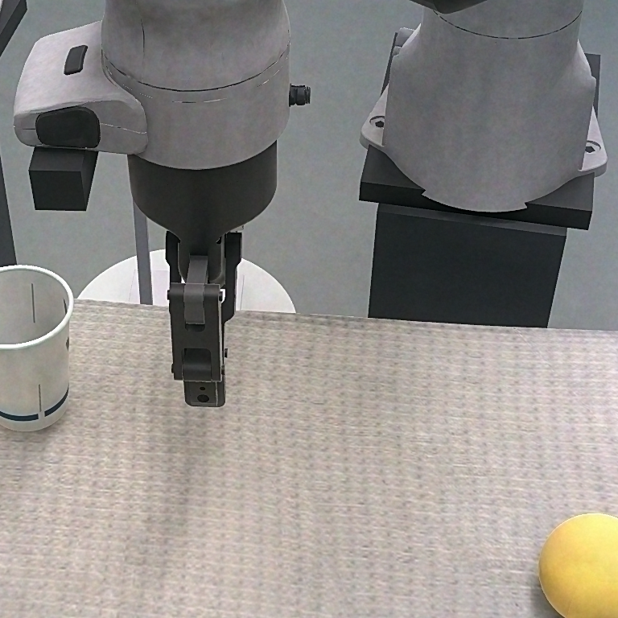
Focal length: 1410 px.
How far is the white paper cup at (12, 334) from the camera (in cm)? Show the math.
Real size ≈ 10.5 cm
Edges: (7, 427), (16, 265)
Apparent size = √((16 − 7)² + (427 − 265)²) = 162 px
Depth = focal length × real size / apparent size = 1410 × 10.5 / 162 = 91.4 cm
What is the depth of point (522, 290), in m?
1.08
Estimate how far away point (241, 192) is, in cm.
68.6
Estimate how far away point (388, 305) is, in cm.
112.8
